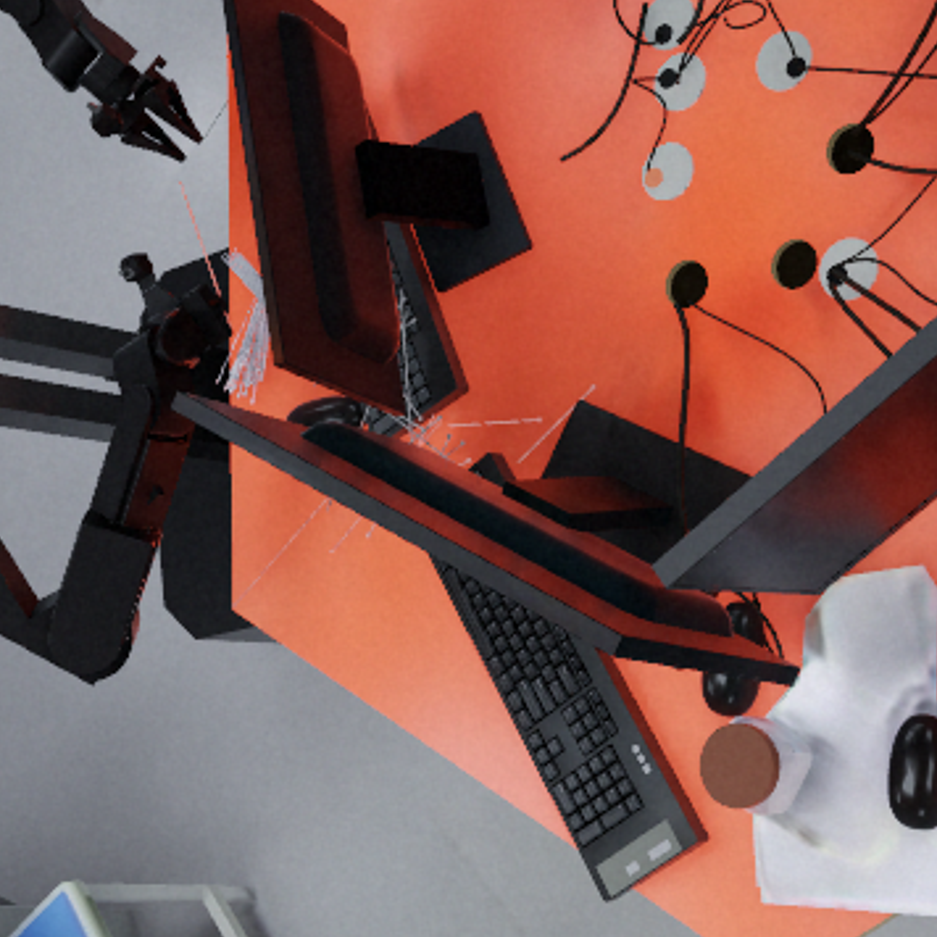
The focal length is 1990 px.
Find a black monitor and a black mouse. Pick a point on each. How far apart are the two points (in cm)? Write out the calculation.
Black monitor: at (275, 32), depth ≈ 209.3 cm
Black mouse: at (933, 788), depth ≈ 180.0 cm
Difference across the image ≈ 96.6 cm
Depth difference = 209.3 − 180.0 = 29.3 cm
Total distance = √(difference across the image² + depth difference²) = √(96.6² + 29.3²) = 100.9 cm
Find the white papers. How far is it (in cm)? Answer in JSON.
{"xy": [861, 706], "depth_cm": 188.0}
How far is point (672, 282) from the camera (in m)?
2.073
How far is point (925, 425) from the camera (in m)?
1.603
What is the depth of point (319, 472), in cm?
179.1
